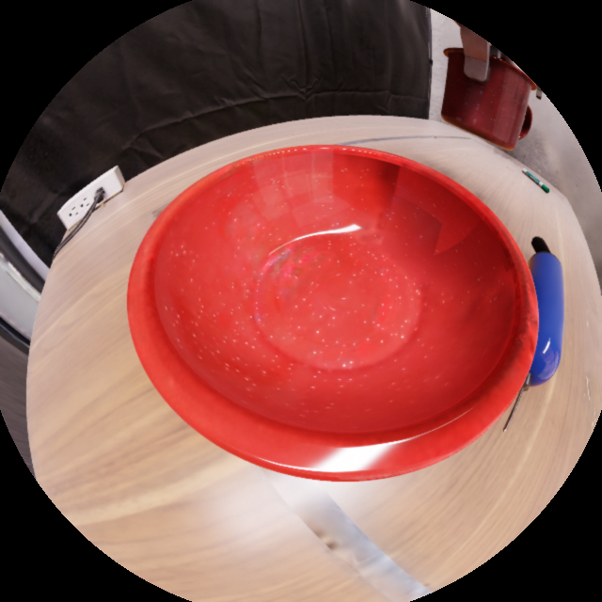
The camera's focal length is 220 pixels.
Input: I'm wondering how far the red bowl at column 330, row 298 is from the white power outlet box at column 79, row 207. Answer in centimetres.
Output: ~45.6 centimetres
Input: How far would I have to move to get from the red cup at column 459, row 107 to the spot at column 263, row 331 in a straight line (centimetres)?
Output: ~23.1 centimetres
Input: Measure the spot at column 329, row 382 to the spot at column 140, row 170, straight line. Answer in centimetres.
Output: ~51.8 centimetres
Input: From the camera's point of view, is the spot at column 140, row 170 or the white power outlet box at column 79, row 207 farther away?
Output: the spot at column 140, row 170
Input: What depth would a depth sensor at the camera report for the spot at column 467, row 167 (centimetres)?
Output: ~25.8 centimetres
Input: checking depth order, the spot at column 263, row 331 or the spot at column 329, row 382 nearer the camera?
Output: the spot at column 329, row 382
Input: depth of the red bowl at column 330, row 298
Answer in centimetres.
Output: ~11.3 centimetres
